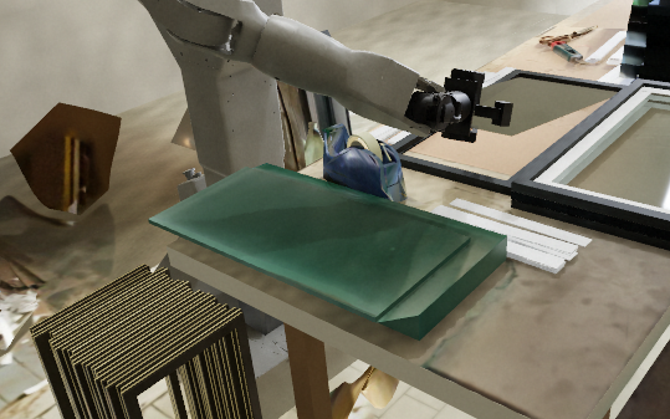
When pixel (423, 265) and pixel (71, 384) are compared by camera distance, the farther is pixel (71, 384).
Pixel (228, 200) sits 1.4 m from the camera.
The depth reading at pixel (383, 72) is 1.2 m.
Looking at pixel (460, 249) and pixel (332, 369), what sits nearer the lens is pixel (460, 249).
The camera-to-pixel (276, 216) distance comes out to 1.3 m.
